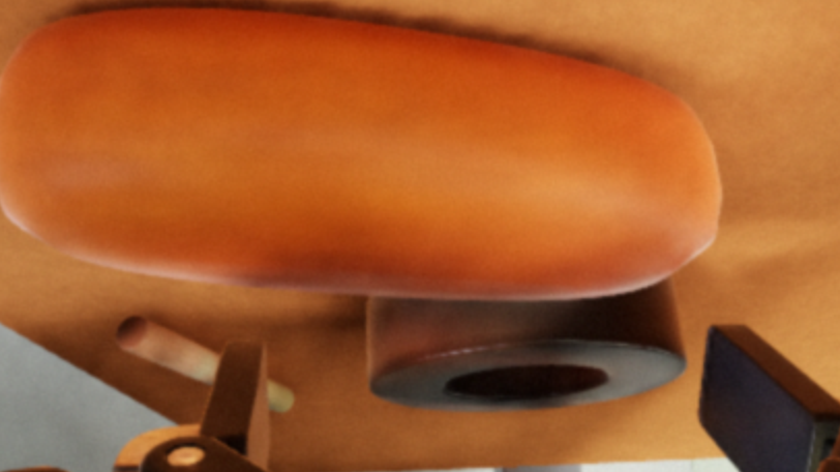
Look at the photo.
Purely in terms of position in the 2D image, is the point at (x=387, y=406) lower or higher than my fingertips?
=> Lower
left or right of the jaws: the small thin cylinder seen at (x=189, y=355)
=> Left
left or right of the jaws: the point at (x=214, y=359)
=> Left
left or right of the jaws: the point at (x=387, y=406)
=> Left
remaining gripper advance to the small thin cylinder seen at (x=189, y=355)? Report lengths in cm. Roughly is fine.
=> Around 3 cm
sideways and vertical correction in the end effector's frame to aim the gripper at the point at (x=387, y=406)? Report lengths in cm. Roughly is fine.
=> Left: 1 cm; down: 7 cm
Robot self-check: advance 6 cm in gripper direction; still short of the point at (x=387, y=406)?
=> Yes
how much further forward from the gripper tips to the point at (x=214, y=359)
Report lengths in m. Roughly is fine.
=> Around 0.04 m
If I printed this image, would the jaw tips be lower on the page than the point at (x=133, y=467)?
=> No
